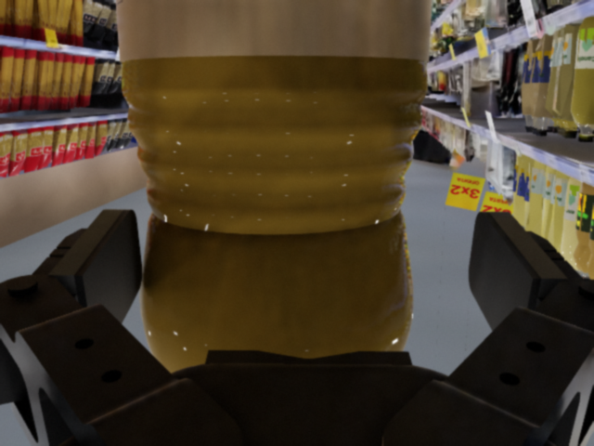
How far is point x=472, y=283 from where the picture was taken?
0.146 metres
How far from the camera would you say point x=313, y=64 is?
0.115 metres
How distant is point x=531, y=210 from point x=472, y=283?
1.699 metres
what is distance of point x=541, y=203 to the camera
1.676 metres
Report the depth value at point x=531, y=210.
1.714 metres
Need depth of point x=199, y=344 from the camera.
0.131 metres
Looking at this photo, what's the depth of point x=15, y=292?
0.099 metres
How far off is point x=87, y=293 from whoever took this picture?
0.112 metres
